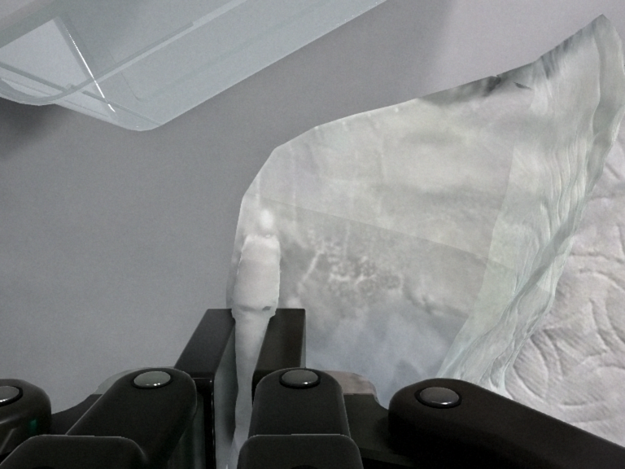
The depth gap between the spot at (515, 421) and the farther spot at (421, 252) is 4.9 cm.
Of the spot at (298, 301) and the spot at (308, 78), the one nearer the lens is the spot at (298, 301).
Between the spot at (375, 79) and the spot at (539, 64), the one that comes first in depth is the spot at (539, 64).
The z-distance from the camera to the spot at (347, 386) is 9.2 cm.
